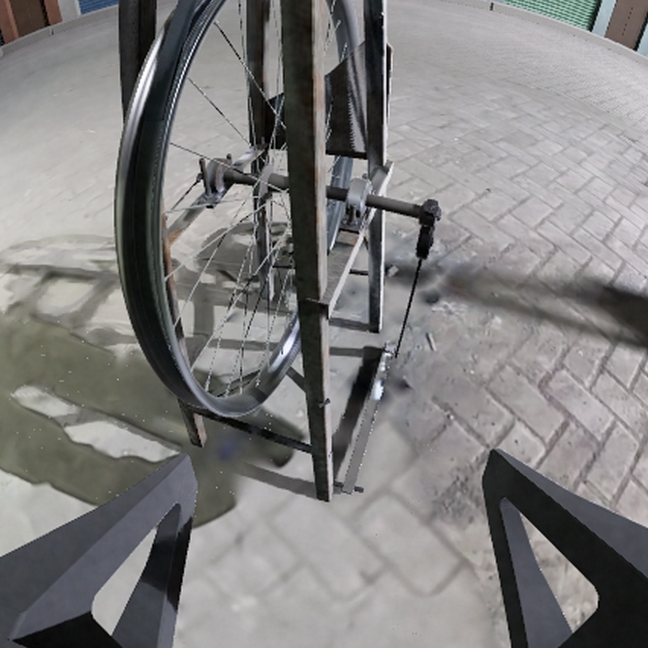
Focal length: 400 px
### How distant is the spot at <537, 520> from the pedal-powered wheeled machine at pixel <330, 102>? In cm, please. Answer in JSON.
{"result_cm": 62.2}

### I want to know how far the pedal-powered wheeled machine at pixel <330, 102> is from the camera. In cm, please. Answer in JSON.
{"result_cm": 56.1}

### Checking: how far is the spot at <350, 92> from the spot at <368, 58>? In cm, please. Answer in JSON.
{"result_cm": 7.1}

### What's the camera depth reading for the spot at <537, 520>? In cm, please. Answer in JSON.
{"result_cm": 7.5}

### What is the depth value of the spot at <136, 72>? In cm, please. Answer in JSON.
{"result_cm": 30.2}

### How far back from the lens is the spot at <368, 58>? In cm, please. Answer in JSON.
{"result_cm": 47.3}

